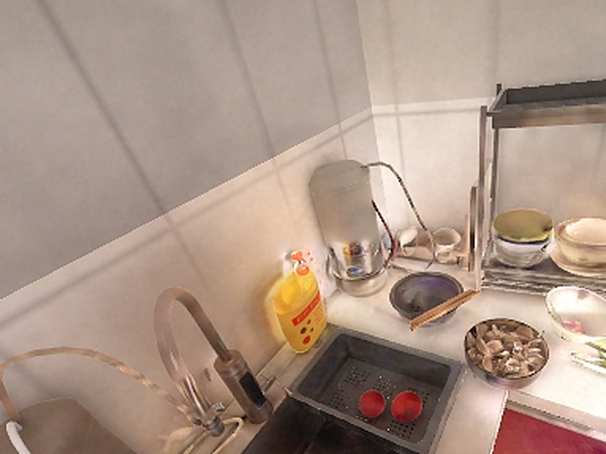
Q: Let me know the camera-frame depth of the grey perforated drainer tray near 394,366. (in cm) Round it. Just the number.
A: 86
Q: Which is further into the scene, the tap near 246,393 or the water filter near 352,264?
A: water filter
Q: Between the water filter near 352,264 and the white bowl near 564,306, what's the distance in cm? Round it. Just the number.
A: 59
